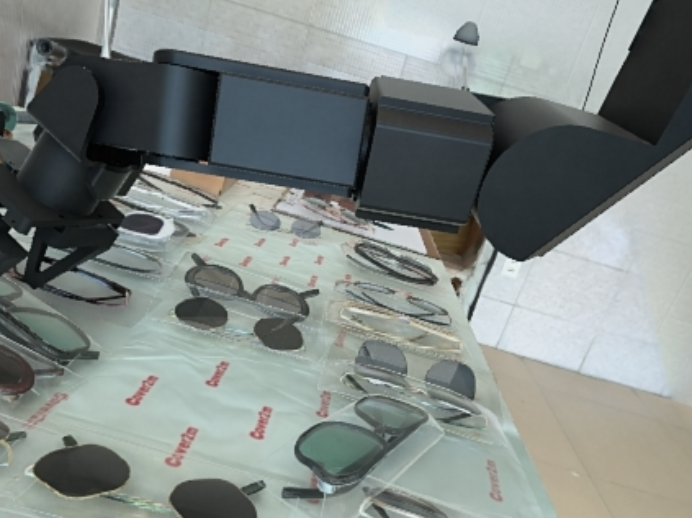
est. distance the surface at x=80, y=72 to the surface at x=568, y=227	34.3 cm.
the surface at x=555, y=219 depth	35.3 cm.
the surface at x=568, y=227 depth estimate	35.7 cm.
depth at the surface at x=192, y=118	33.7 cm.
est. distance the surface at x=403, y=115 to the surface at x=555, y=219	12.7 cm.
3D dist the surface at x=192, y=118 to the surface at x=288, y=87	6.7 cm.
